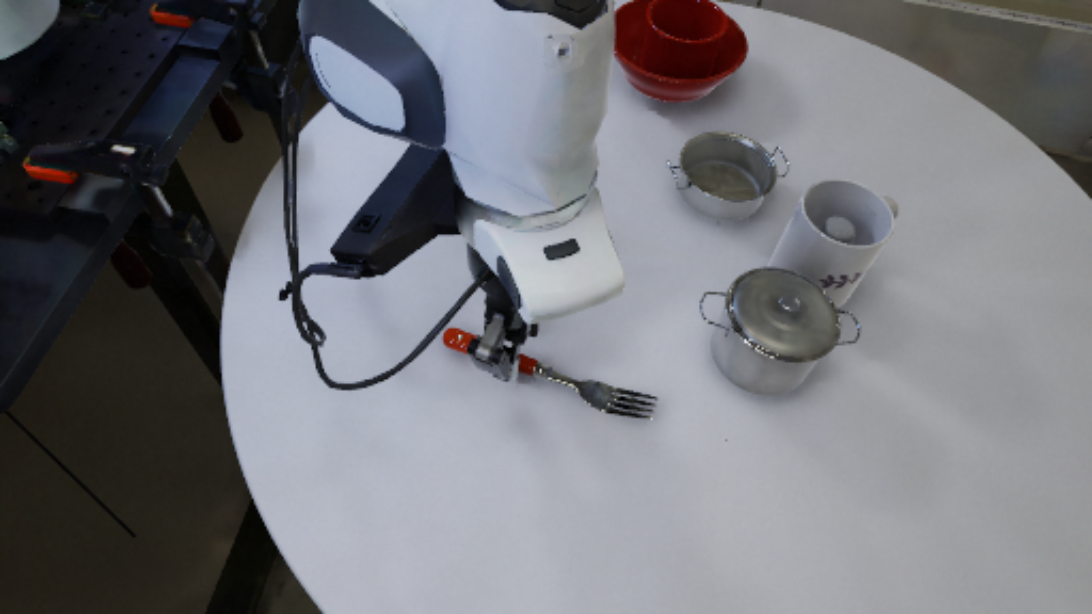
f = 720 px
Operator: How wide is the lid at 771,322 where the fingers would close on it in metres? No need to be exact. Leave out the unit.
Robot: 0.09
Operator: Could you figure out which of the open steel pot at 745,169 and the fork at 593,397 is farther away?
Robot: open steel pot
